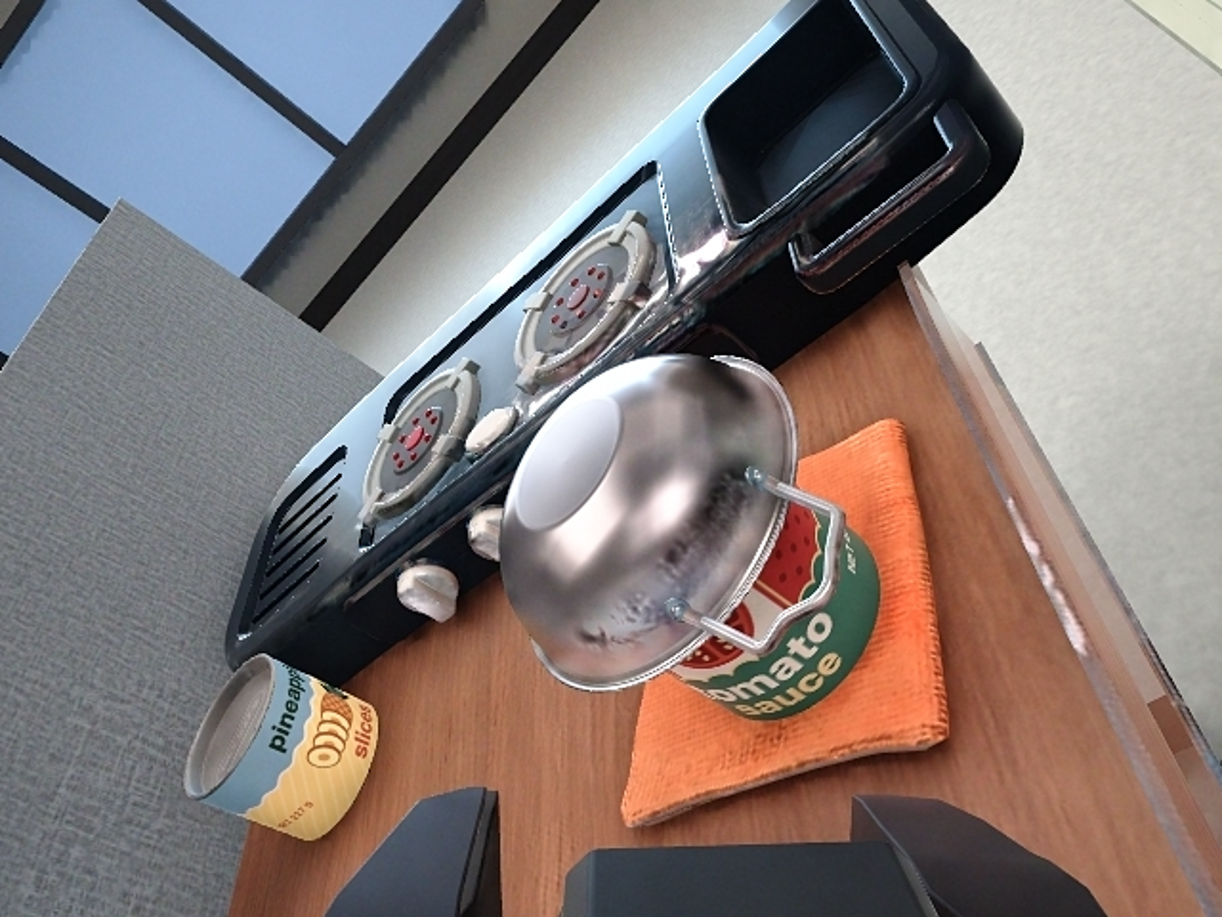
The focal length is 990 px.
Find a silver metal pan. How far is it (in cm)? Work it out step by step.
Location: (592, 572)
Endpoints: (509, 599), (797, 458)
Apparent size = √((797 − 509)² + (599 − 458)²) = 321 px
Real size ≈ 7.9 cm
Depth = focal length × real size ÷ apparent size = 990 × 7.9 ÷ 321 = 24.4 cm
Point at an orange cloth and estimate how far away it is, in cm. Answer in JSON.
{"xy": [665, 770], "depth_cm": 29.3}
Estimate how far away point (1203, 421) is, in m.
0.990
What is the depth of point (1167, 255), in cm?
112.9
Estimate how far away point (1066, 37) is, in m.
1.472
